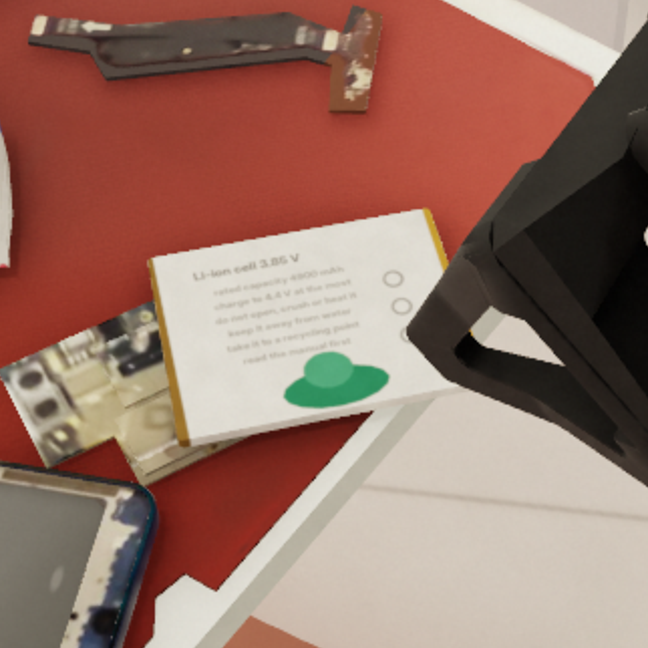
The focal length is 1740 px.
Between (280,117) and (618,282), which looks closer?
(618,282)

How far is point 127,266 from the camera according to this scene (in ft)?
1.68

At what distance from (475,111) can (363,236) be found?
64mm

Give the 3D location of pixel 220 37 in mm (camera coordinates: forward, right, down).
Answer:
(560, -34, -93)

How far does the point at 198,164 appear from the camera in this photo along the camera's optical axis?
1.753 feet

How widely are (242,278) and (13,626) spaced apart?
11.9cm

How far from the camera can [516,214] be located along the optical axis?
10.47 inches

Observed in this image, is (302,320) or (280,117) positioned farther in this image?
(280,117)

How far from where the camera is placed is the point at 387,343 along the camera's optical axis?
1.593ft

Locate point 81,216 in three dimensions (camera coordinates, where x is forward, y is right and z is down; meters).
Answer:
(0.525, -0.073, -0.033)

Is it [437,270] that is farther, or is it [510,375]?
[437,270]

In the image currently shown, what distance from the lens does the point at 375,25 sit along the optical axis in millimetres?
560

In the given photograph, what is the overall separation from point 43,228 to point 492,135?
0.14m

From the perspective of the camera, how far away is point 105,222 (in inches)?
20.60

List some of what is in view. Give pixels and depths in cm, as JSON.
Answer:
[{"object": "circuit board", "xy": [93, 365], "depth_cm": 49.1}, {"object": "white phone battery", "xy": [294, 318], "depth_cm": 49.1}, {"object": "dark flex cable board", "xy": [349, 91], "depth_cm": 54.4}]

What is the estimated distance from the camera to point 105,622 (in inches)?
17.33

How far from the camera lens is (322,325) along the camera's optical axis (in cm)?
48.9
